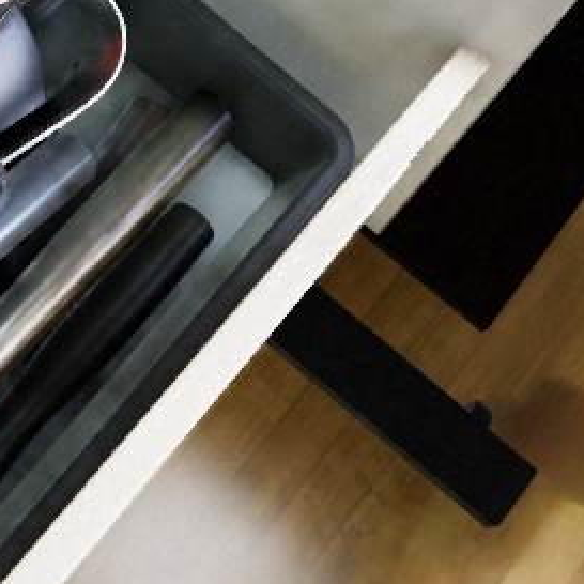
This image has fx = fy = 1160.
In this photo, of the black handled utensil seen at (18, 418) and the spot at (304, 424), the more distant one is the spot at (304, 424).
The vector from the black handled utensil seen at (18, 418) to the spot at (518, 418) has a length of 0.94 metres.
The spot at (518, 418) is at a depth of 1.24 metres.
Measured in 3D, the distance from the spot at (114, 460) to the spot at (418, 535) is 0.91 metres.
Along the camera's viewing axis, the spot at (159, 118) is 0.42 metres out.
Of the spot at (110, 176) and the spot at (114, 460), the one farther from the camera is the spot at (110, 176).
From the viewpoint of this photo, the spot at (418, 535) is 1.17 metres away.
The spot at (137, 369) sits 0.37 metres from the camera.
